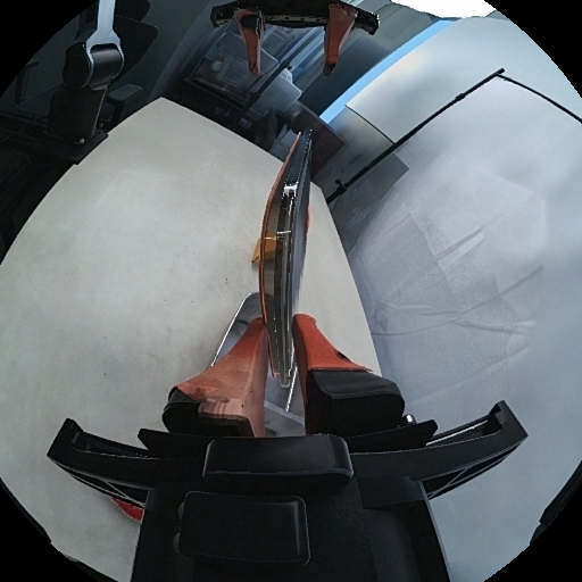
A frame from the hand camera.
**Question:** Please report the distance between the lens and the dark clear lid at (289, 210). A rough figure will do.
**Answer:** Approx. 3 inches

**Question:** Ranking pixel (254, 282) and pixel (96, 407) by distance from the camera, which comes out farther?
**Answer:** Pixel (254, 282)

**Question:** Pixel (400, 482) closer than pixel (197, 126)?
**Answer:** Yep

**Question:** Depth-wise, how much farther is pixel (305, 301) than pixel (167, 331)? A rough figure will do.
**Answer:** Approx. 8 inches

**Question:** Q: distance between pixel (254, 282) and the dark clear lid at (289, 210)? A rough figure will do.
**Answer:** Approx. 13 inches

